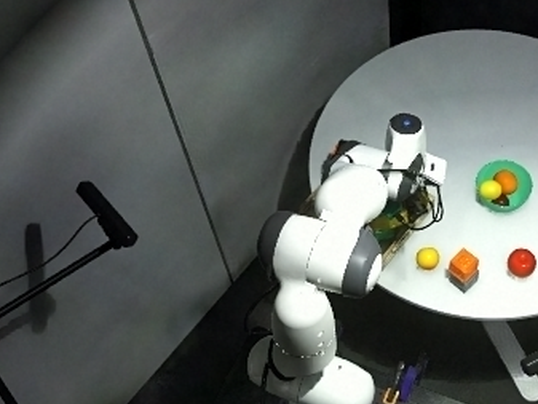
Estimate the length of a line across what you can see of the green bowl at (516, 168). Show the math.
True span ~ 14.8 cm
Edge pixels: (484, 166), (522, 204)
Apparent span = sqrt((522 - 484)**2 + (204 - 166)**2) = 54 px
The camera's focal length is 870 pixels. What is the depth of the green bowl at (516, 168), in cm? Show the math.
Depth = focal length * true span / apparent span = 870 * 14.8 / 54 = 238.4 cm
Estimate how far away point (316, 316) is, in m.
1.46
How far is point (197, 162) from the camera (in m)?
2.52
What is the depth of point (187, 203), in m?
2.59
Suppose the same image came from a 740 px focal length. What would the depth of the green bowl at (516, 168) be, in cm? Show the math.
Depth = focal length * true span / apparent span = 740 * 14.8 / 54 = 202.8 cm
